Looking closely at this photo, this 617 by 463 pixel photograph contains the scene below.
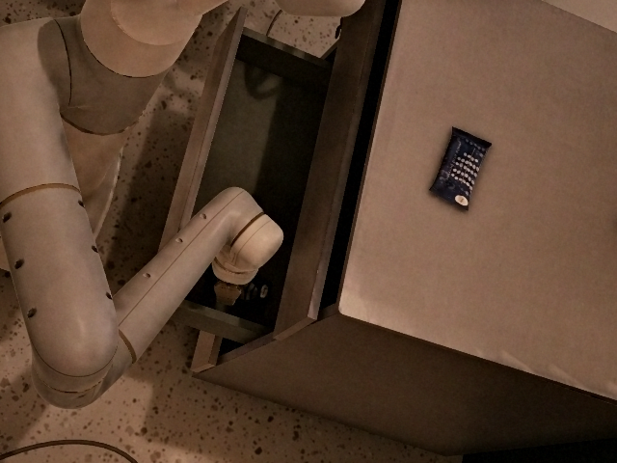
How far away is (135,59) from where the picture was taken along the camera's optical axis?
4.615 ft

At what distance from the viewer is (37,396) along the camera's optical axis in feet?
7.130

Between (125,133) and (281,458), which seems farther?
(281,458)

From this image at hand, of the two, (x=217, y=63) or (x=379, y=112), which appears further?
(x=217, y=63)

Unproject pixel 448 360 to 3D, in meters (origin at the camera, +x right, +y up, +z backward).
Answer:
(0.210, -0.193, -1.646)

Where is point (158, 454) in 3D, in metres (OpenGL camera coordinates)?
(-0.305, -0.453, -2.234)

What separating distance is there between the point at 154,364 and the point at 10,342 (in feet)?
0.967

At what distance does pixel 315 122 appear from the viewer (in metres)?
2.156

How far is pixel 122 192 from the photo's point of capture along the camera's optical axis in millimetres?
2339

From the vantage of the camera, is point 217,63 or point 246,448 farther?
point 246,448

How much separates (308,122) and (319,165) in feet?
1.169

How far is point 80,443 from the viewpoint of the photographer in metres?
2.174

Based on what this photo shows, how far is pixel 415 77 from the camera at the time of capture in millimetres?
1654

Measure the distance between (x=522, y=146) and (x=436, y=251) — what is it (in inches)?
9.36

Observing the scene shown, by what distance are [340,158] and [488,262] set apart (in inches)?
11.12

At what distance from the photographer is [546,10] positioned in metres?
1.778

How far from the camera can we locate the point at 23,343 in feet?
7.179
